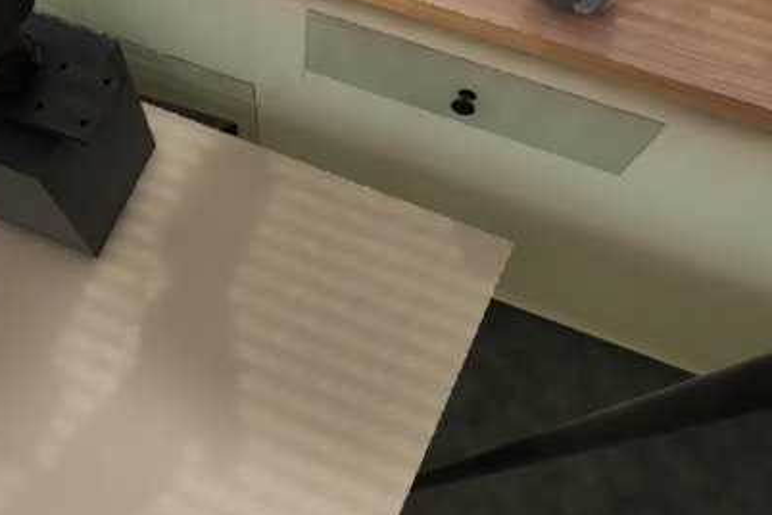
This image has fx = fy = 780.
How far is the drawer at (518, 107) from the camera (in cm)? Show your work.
Physical span ≈ 39.9 cm
Edges: (307, 37), (641, 148)
Span in the image = sqrt((641 - 307)^2 + (148 - 37)^2) = 352 px
Distance from the camera = focal length * physical span / span in the image = 780 * 39.9 / 352 = 88.4 cm
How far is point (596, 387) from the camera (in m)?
1.495
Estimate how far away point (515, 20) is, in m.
0.762
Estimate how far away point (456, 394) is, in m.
1.493
